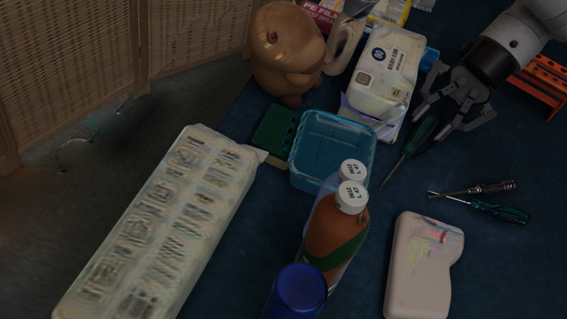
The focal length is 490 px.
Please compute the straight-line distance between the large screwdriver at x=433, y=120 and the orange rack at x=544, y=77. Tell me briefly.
roughly 26.3 cm

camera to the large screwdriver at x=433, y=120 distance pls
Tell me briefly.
Roughly 83.5 cm from the viewpoint.

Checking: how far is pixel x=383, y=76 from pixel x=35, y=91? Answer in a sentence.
I'd say 104.5 cm.

